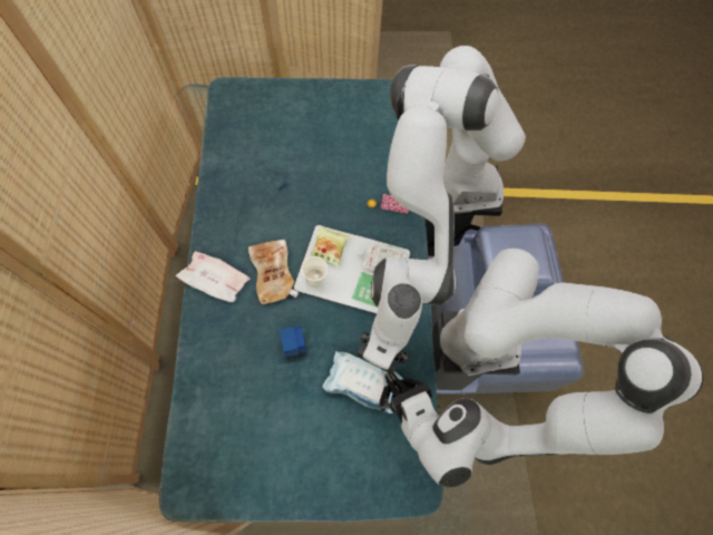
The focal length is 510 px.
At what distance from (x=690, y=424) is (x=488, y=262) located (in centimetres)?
134.5

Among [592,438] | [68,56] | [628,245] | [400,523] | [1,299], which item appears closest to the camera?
[592,438]

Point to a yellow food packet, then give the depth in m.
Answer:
(329, 242), 1.491 m

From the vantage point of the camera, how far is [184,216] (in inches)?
93.71

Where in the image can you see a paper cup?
(308, 272)

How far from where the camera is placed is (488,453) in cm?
108.8

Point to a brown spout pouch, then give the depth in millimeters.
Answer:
(270, 289), 1445 millimeters

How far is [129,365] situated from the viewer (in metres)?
1.82

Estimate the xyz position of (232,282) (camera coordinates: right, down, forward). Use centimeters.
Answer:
(-35.6, 4.3, 144.7)

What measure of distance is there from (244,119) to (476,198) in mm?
808

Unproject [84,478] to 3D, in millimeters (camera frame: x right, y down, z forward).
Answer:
(-814, 631, 1511)

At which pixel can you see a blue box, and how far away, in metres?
(291, 347), 1.332 metres

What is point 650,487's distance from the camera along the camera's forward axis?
200.0 centimetres

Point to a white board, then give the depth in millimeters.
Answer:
(345,275), 1483 millimeters

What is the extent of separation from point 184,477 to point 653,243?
2291 mm

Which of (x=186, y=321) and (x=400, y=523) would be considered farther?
(x=400, y=523)

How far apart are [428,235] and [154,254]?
111.1 centimetres

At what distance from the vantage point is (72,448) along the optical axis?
4.754 ft

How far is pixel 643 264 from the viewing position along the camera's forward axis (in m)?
2.39

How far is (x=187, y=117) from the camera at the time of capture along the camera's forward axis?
222.5cm

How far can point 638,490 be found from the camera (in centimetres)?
199.3

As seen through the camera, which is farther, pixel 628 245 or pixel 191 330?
pixel 628 245
